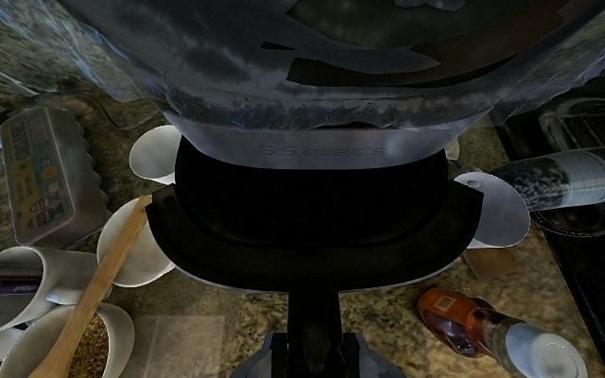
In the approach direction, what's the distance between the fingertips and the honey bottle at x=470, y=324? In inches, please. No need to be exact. around 3 inches
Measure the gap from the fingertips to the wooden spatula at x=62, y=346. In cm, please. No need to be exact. around 31 centimeters
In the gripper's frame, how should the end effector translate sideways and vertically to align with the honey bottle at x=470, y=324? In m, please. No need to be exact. 0.17 meters to the right, then 0.03 meters down
